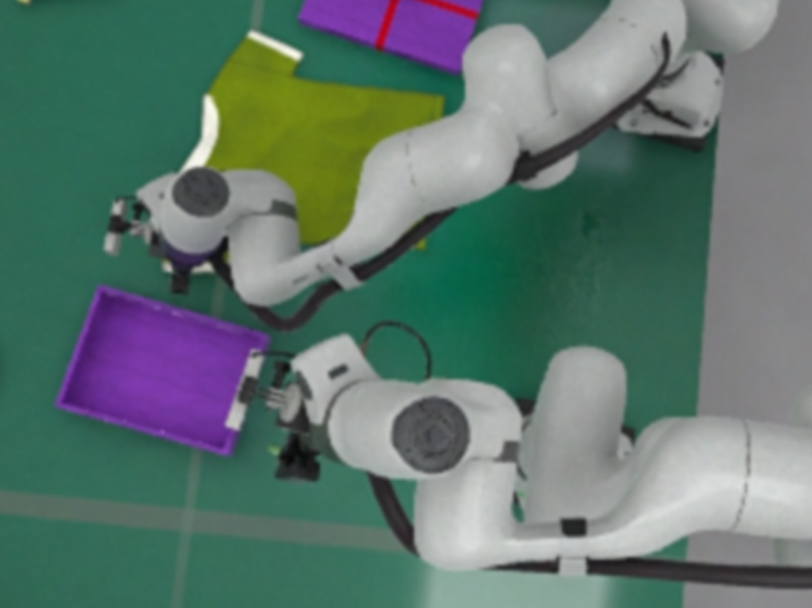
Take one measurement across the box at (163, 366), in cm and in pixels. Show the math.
Physical size ≈ 20.7 cm
Opposite edges: (144, 432), (181, 309)
Size in pixels = √((181 − 144)² + (432 − 309)²) = 128 px
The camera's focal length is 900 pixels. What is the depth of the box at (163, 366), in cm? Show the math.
Depth = focal length × physical size ÷ size in pixels = 900 × 20.7 ÷ 128 = 145.5 cm
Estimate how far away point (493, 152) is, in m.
1.117
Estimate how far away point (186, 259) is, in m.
1.295
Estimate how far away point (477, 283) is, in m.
1.539
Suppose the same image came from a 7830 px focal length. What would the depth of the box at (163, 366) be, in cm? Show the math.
Depth = focal length × physical size ÷ size in pixels = 7830 × 20.7 ÷ 128 = 1266.3 cm
